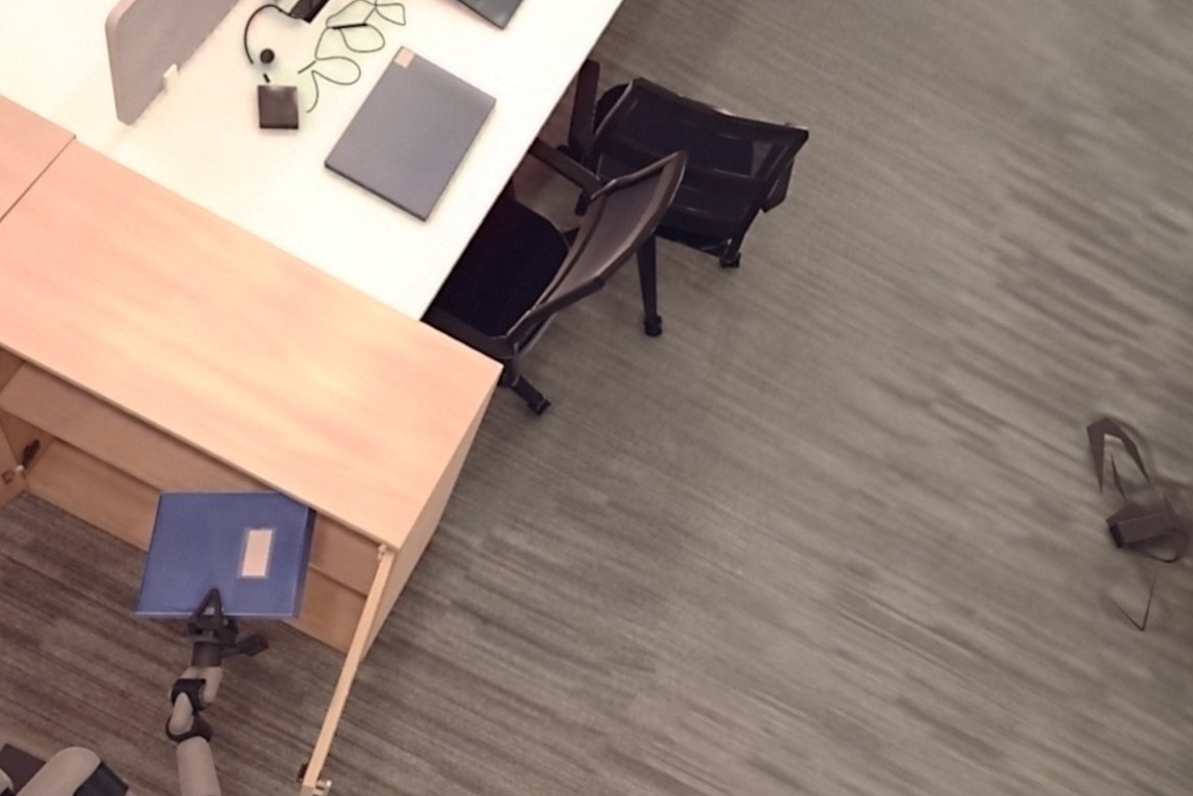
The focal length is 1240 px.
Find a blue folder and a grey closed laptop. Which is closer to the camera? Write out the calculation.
Blue folder: pixel (271, 525), depth ≈ 229.7 cm
Grey closed laptop: pixel (410, 141), depth ≈ 261.3 cm
Depths: 229.7 < 261.3
Closer: blue folder
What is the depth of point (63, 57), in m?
2.503
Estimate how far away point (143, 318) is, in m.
2.171
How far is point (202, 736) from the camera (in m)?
2.164
